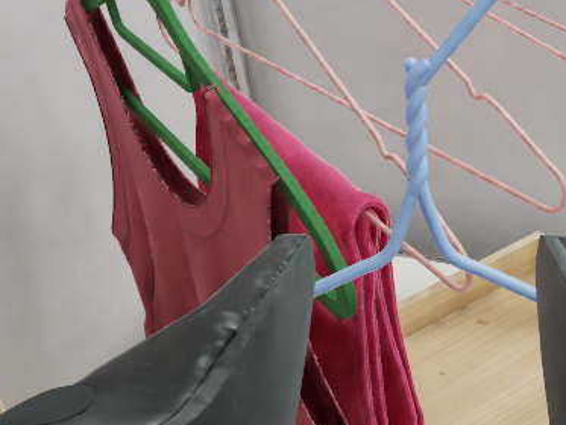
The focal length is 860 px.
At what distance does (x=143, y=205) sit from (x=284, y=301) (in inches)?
20.76

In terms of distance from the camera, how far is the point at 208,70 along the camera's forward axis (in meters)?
0.41

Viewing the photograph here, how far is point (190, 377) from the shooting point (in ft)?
0.30

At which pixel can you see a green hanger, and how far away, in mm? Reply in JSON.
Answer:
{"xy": [196, 69], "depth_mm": 420}

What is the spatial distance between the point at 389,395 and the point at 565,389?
476mm

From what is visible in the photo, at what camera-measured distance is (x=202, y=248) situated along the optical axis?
0.53 metres

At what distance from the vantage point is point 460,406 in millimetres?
791

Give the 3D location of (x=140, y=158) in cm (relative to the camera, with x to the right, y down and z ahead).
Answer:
(-9.5, -3.8, 61.1)

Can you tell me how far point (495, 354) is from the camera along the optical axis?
83.5 centimetres

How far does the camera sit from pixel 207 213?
1.648 ft

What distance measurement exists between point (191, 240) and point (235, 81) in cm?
52.3

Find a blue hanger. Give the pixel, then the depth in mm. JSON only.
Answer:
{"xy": [413, 146], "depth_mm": 194}

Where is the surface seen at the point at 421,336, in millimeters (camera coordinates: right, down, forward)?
(142, 126, 876)

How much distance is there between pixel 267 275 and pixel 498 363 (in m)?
0.74

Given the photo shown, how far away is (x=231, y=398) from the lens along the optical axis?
94 mm

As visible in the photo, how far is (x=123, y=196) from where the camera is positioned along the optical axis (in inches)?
26.88
